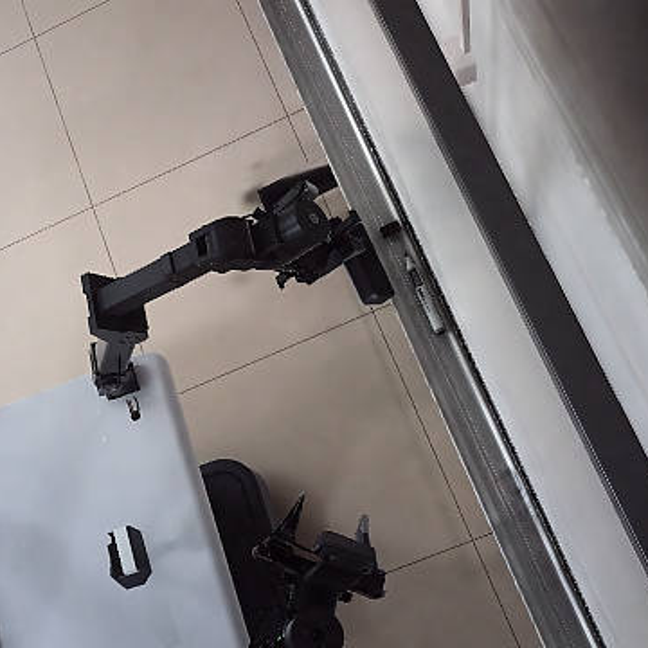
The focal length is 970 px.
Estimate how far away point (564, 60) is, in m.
1.51
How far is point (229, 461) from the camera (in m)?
2.33
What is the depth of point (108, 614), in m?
1.69
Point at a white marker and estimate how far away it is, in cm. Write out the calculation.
Location: (438, 330)
Edges: (405, 253), (441, 334)
Apparent size = sqrt((441 - 405)**2 + (334 - 253)**2) = 89 px
Real size ~ 13.7 cm
Depth = focal length * real size / apparent size = 970 * 13.7 / 89 = 149.3 cm
